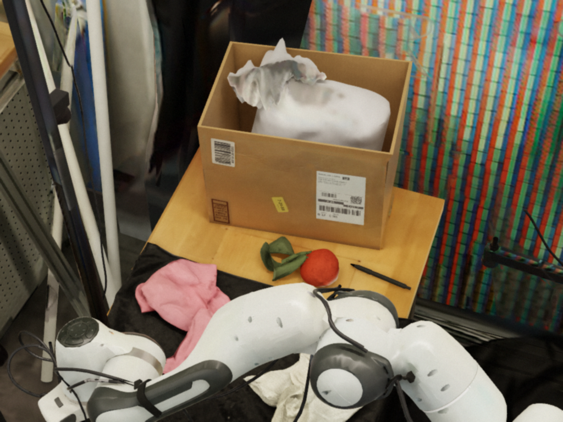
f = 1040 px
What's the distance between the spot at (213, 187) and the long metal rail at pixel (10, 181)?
approx 0.61 m
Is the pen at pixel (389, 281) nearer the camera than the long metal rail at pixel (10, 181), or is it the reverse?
The pen is in front.
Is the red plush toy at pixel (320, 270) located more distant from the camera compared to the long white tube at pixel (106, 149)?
No.
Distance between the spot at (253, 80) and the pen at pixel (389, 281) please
Around 0.51 m, point to point.
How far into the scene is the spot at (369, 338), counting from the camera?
I'd estimate 1.53 m.
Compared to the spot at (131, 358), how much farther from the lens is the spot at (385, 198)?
The spot at (385, 198) sits 0.47 m further back.
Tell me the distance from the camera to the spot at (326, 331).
About 1.56 m.
